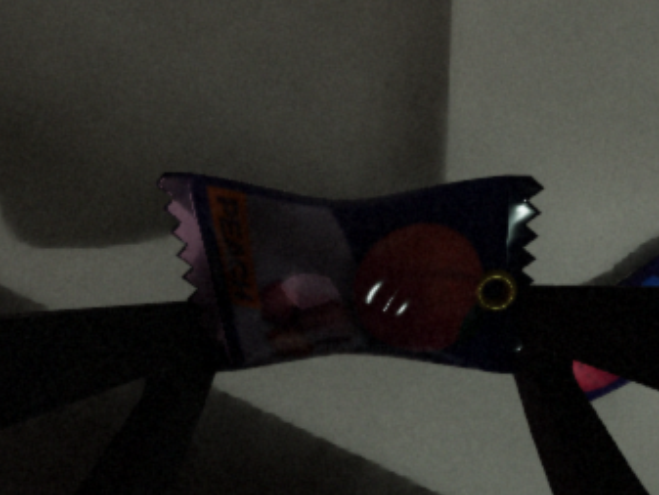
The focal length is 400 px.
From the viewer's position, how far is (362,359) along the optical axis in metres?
0.138

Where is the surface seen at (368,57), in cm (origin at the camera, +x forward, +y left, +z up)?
(11.1, -1.1, 5.2)

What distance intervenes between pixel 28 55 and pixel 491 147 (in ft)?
0.431

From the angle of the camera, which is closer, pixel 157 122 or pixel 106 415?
pixel 157 122

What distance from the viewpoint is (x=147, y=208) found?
132 millimetres

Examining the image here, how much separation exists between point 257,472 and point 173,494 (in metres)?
0.036

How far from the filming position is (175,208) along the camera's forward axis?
6.9 cm

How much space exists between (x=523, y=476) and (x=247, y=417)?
106 mm

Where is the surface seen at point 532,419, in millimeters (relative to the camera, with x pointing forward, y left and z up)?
(62, -33, -28)

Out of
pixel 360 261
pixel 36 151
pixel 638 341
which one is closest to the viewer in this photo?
pixel 638 341

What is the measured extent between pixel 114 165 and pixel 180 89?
3.1 cm

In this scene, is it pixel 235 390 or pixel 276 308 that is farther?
pixel 235 390

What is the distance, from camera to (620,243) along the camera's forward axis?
0.115 m

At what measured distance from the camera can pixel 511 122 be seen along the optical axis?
11.0cm

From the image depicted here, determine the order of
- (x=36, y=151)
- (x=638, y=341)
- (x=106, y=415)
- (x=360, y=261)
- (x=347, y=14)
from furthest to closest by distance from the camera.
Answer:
(x=106, y=415), (x=36, y=151), (x=347, y=14), (x=360, y=261), (x=638, y=341)

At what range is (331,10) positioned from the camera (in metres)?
0.109

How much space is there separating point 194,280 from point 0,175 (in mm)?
101

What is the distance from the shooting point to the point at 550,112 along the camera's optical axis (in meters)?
0.108

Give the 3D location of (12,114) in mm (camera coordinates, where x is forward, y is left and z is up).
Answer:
(129, 89, 38)

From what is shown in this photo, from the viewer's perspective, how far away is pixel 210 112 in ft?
0.397

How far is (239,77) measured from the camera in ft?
0.384

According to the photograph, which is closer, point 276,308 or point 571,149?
point 276,308

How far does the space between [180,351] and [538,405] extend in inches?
2.27
